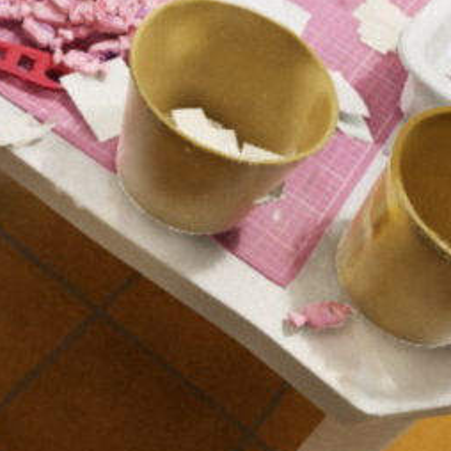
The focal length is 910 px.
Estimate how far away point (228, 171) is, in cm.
63.2
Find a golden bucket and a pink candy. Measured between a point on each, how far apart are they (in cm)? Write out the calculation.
Golden bucket: pixel (219, 70), depth ≈ 74.1 cm
Pink candy: pixel (105, 25), depth ≈ 76.5 cm
Difference across the image ≈ 10.3 cm
Depth difference = 76.5 - 74.1 = 2.4 cm
Straight-line distance = sqrt(difference across the image^2 + depth difference^2) = sqrt(10.3^2 + 2.4^2) = 10.6 cm
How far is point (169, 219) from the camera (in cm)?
70.5
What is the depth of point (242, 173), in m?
0.633
